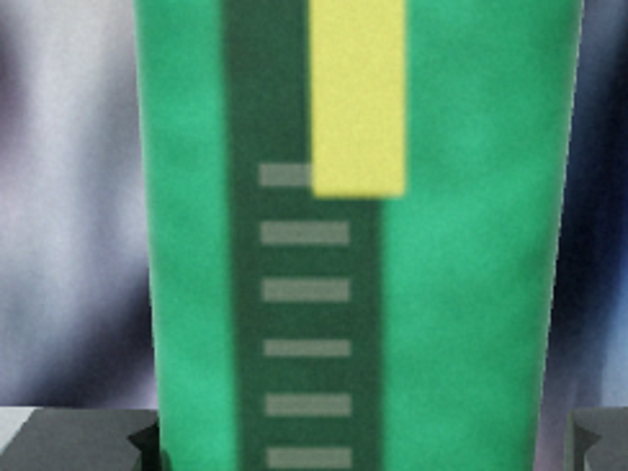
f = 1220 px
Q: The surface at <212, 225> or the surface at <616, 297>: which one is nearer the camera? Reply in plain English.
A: The surface at <212, 225> sits closer.
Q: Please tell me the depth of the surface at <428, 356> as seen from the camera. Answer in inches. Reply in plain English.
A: It's 3.2 inches away.
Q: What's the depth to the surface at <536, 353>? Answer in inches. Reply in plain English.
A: It's about 3.3 inches away.
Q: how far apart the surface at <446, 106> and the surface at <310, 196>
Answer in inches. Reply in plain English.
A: Around 0.4 inches.
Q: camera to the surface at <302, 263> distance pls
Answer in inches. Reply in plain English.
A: The depth is 3.2 inches.
